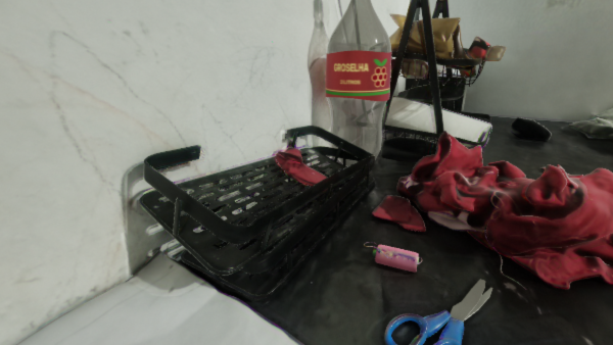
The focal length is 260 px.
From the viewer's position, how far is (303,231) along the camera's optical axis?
0.950 feet

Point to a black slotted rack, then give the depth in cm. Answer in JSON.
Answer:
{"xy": [265, 266], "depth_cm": 25.1}

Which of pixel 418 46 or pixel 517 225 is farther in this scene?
pixel 418 46

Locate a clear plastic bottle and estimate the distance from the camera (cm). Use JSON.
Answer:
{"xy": [366, 58], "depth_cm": 41.1}

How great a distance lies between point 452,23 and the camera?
1.367ft

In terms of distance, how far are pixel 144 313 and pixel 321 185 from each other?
0.644 feet

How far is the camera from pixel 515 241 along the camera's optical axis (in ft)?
0.86

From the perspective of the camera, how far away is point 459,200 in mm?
300

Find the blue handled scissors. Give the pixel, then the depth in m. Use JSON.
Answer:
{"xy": [435, 321], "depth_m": 0.218}

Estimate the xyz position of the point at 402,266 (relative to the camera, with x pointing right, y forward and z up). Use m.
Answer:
(0.103, 0.273, -0.098)

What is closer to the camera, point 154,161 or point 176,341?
point 176,341

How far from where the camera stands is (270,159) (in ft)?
1.37

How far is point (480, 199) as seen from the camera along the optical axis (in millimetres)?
299

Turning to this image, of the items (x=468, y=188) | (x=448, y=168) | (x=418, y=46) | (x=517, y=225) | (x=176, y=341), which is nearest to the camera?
(x=176, y=341)

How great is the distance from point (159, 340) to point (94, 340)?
0.05 metres

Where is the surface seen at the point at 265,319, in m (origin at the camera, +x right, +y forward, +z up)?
(-0.032, 0.233, -0.122)

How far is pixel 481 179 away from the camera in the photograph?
14.32 inches

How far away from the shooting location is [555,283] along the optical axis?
0.24 meters

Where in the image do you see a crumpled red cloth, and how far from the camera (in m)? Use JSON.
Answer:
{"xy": [578, 215], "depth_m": 0.229}

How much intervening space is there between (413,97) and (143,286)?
0.54 metres

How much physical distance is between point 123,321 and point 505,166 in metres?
0.48

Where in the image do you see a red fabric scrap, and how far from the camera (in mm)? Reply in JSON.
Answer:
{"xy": [305, 175], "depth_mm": 402}
